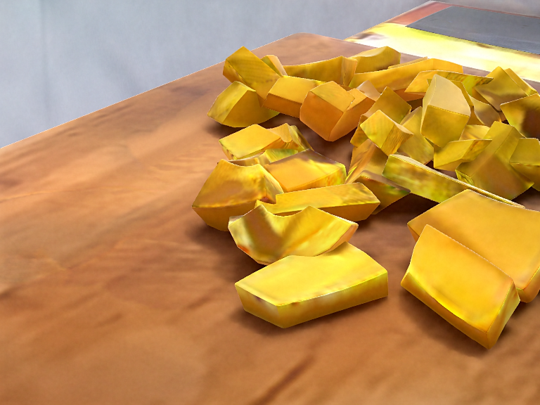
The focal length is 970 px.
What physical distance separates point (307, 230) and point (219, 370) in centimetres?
6.7

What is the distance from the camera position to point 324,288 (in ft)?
1.013

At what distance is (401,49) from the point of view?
2.157 ft

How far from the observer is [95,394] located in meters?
0.271

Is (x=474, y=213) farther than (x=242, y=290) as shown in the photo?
Yes

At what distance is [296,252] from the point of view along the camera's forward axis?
1.073ft

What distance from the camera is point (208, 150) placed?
1.418 ft

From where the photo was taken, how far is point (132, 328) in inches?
11.89

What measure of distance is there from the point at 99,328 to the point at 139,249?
0.052 meters

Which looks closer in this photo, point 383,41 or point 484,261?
point 484,261

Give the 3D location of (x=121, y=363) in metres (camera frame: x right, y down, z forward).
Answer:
(-0.043, 0.047, 0.285)

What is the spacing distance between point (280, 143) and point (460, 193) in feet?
0.259

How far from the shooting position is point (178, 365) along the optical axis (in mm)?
285

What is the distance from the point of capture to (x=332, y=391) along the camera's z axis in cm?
27.6

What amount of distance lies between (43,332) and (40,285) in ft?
0.094

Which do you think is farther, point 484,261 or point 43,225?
point 43,225

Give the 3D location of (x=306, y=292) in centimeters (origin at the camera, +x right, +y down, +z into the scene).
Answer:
(1.1, 2.8, 30.7)
